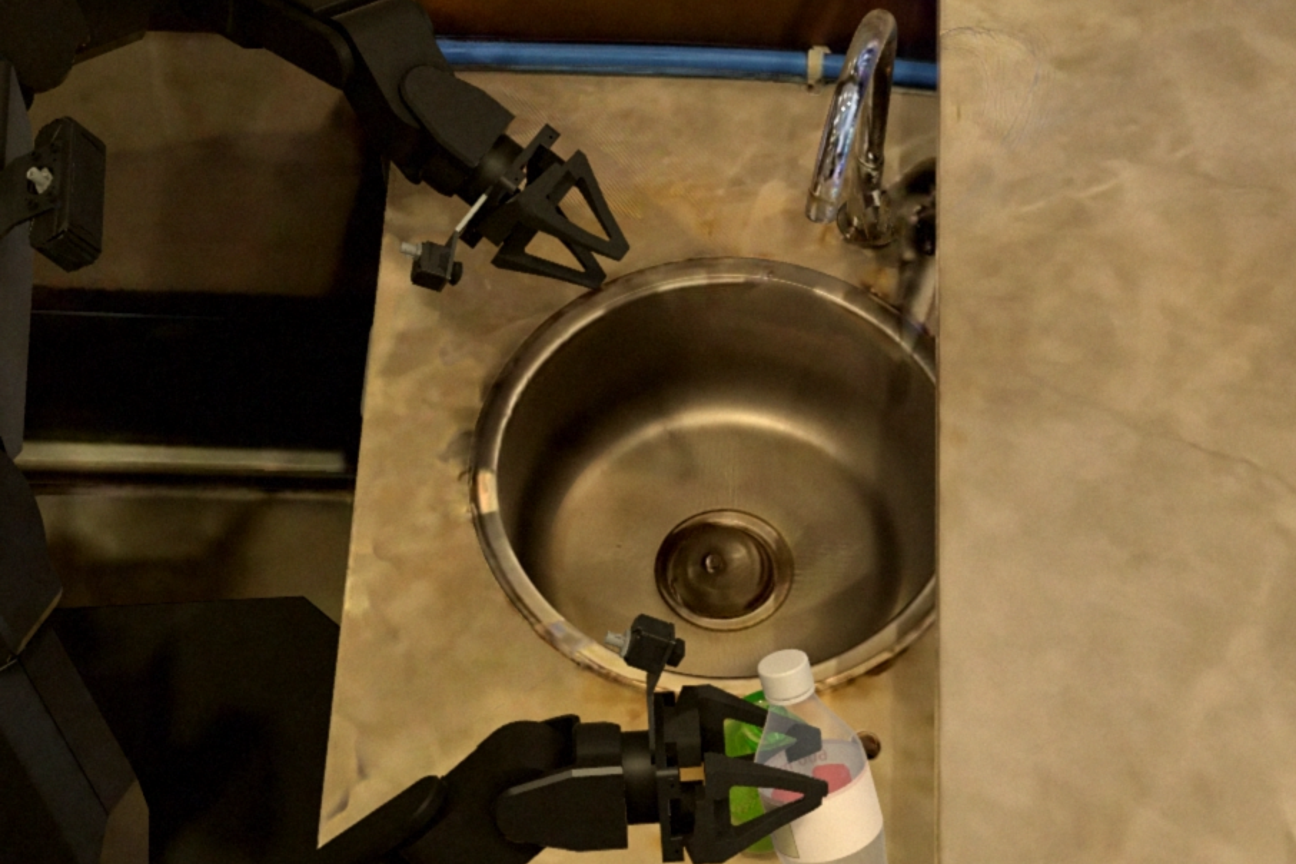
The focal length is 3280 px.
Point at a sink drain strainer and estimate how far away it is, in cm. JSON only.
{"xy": [707, 561], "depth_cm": 264.7}
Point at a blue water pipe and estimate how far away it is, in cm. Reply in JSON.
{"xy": [578, 56], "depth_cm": 271.1}
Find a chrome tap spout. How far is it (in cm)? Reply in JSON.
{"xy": [864, 70], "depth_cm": 231.9}
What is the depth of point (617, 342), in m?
2.650
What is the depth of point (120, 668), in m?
3.083
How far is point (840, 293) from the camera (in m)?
2.613
